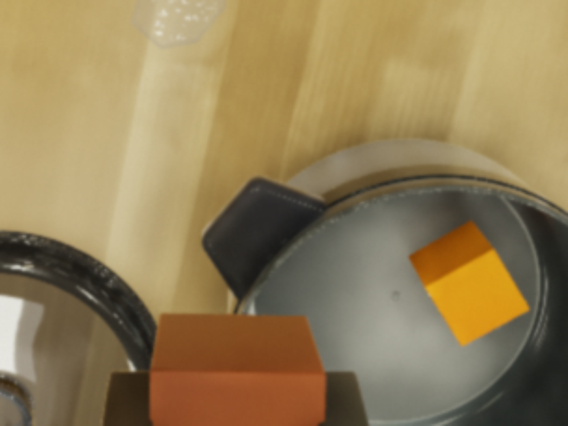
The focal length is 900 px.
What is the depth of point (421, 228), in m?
0.313
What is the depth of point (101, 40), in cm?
30.1
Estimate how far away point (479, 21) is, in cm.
29.9
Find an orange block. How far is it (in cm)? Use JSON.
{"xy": [479, 303], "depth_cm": 29.2}
